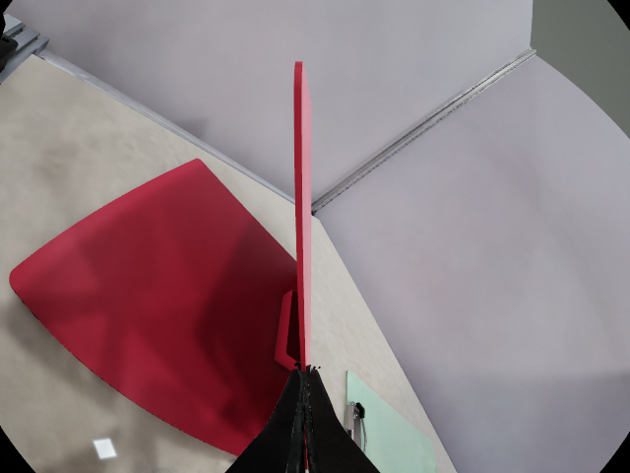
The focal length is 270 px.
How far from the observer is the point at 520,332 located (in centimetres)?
45.9

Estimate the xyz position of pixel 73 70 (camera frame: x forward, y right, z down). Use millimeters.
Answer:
(202, -319, -219)

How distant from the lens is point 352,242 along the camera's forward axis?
0.706 m

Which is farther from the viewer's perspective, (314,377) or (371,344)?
(371,344)

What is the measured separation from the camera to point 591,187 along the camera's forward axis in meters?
0.418

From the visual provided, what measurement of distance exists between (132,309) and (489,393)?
686 mm

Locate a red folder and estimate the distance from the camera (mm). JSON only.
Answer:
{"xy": [171, 253], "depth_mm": 208}

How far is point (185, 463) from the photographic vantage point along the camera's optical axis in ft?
0.342

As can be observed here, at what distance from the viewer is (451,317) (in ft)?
1.796

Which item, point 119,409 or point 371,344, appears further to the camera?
point 371,344

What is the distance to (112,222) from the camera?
0.166m

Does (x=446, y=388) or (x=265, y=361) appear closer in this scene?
(x=265, y=361)

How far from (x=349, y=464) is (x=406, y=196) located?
0.679 metres

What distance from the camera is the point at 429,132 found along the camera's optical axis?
66.8 cm

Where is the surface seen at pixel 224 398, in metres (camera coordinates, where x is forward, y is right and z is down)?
(0.161, -0.065, 0.116)

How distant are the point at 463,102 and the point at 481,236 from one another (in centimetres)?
40.0

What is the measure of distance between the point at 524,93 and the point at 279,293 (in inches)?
33.66

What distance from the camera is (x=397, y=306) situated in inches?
24.17
